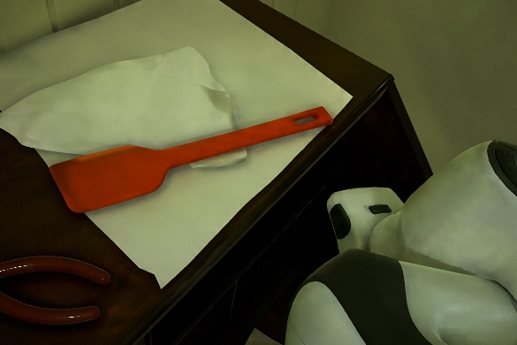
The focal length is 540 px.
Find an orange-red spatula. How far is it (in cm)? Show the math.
Location: (149, 167)
Edge pixels: (60, 190), (331, 116)
Size in pixels = √((331 − 60)² + (190 − 116)²) = 281 px
Actual size ≈ 25.5 cm
Depth = focal length × actual size / size in pixels = 540 × 25.5 / 281 = 49.0 cm
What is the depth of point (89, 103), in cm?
47.9
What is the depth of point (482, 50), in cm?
100.6
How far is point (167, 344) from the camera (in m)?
0.491
